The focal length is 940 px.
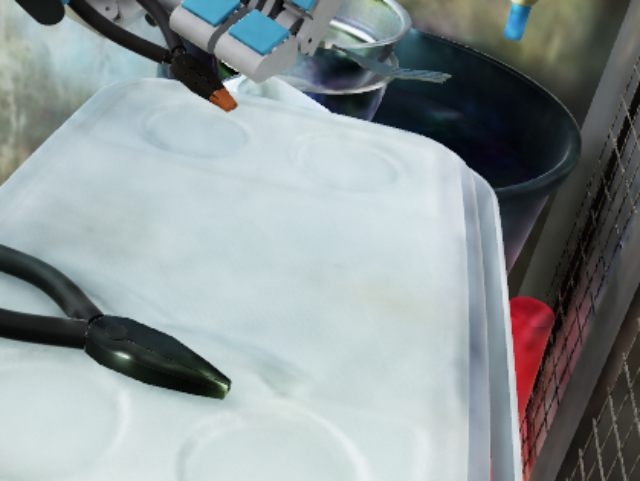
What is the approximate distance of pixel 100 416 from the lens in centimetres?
38.1

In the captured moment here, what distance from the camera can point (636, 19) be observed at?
170.8 cm

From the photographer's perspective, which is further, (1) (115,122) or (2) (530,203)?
(2) (530,203)

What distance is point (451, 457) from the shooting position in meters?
0.40

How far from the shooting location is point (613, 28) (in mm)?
1808

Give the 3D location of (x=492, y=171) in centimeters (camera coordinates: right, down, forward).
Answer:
(28.0, -11.3, 157.5)

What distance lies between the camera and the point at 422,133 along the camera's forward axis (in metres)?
1.65

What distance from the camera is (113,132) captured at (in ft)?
1.91

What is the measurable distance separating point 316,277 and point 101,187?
135 millimetres

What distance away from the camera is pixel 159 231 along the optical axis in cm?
49.8

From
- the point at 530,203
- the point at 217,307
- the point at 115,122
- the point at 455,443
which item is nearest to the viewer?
the point at 455,443

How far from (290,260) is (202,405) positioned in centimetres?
12.4

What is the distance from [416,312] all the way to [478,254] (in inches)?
3.25

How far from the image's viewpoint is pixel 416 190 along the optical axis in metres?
0.59

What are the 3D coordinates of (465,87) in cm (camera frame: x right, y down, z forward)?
(26.3, -27.9, 174.3)

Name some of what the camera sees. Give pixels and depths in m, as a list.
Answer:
- small pliers (206, 81): 0.431 m
- black pliers (184, 370): 0.395 m

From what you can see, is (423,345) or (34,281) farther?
(423,345)

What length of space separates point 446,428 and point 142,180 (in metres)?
0.23
